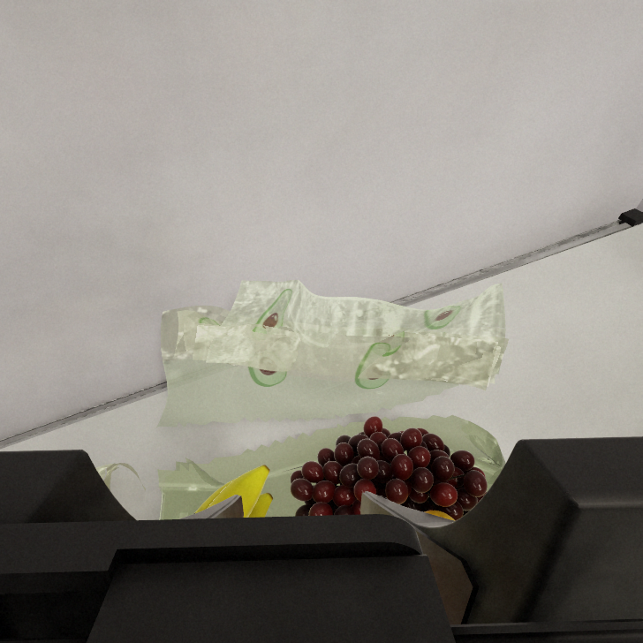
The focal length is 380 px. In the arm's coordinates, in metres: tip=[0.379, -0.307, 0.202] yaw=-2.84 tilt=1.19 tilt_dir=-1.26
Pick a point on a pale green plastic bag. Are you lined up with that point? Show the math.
Pale green plastic bag: at (399, 364)
Spot straight below the gripper: (306, 570)
Gap right in the image ≈ 0.099 m
Gap up in the image ≈ 0.181 m
Image right, in the arm's axes = (cos(yaw), sin(yaw)) = (cos(-2.84), sin(-2.84)) = (-0.955, -0.297)
Image up, in the arm's axes = (-sin(yaw), cos(yaw)) = (0.297, -0.955)
Move = gap right · image right + gap up · image up = 0.099 · (-0.955, -0.297) + 0.181 · (0.297, -0.955) = (-0.041, -0.202) m
New position = tip + move = (0.379, -0.307) + (-0.041, -0.202) = (0.338, -0.509) m
Length of the move = √((-0.041)² + (-0.202)²) = 0.206 m
Lined up (within 0.02 m)? 0.206 ≥ 0.02, so no
